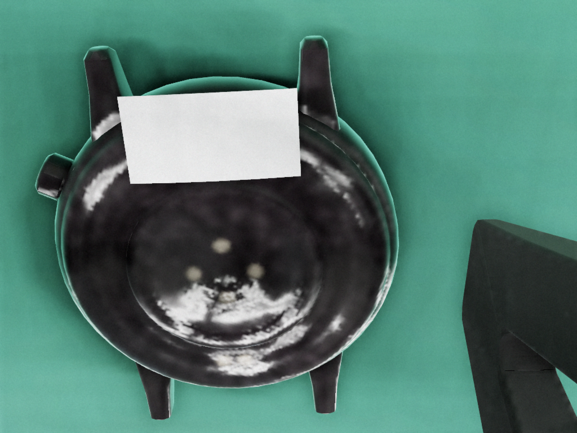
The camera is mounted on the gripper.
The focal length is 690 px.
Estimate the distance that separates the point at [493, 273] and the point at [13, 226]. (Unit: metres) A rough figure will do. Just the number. 0.07
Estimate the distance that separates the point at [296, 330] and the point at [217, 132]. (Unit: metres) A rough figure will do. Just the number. 0.03
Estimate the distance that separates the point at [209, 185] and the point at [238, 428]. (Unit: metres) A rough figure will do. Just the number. 0.05
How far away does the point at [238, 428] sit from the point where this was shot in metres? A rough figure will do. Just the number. 0.12
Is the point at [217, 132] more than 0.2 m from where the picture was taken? no
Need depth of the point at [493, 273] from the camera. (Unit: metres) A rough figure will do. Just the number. 0.07
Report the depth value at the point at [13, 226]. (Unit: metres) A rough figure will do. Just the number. 0.10
